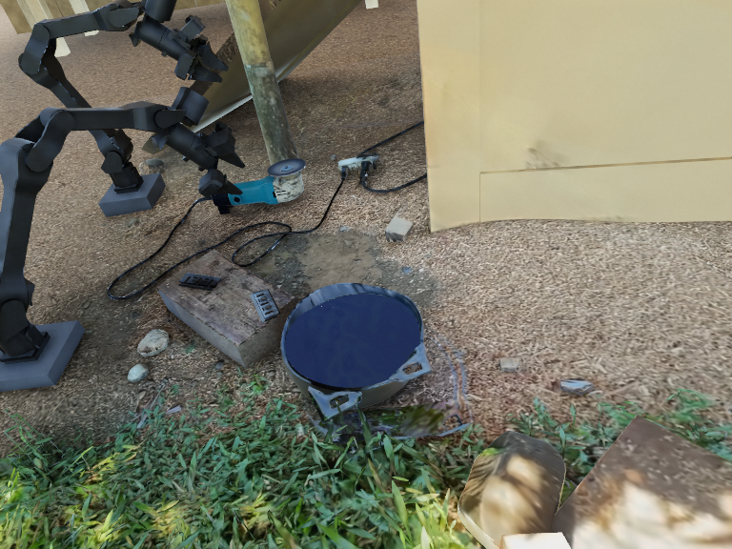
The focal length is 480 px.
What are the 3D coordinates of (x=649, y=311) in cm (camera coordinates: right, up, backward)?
(48.1, -6.2, -80.6)

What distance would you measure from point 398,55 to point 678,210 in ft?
4.820

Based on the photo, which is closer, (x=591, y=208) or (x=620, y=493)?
(x=620, y=493)

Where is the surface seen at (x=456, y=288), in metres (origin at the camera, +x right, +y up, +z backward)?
(0.174, -0.027, -0.920)

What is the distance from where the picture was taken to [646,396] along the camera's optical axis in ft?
2.276

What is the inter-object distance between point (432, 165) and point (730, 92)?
533 mm

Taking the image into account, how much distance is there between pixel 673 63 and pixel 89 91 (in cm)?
246.4

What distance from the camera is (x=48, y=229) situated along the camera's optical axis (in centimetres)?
136.8

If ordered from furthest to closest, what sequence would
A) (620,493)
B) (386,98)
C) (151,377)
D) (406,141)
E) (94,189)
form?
(386,98) → (94,189) → (406,141) → (151,377) → (620,493)

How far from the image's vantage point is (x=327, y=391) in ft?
2.259

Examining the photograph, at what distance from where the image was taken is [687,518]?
19.58 inches

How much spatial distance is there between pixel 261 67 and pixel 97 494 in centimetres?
98.4

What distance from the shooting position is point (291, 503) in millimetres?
604

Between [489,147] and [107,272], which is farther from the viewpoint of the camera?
[107,272]

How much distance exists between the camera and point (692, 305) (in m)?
0.804

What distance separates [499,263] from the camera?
36.85 inches

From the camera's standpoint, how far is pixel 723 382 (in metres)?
0.691
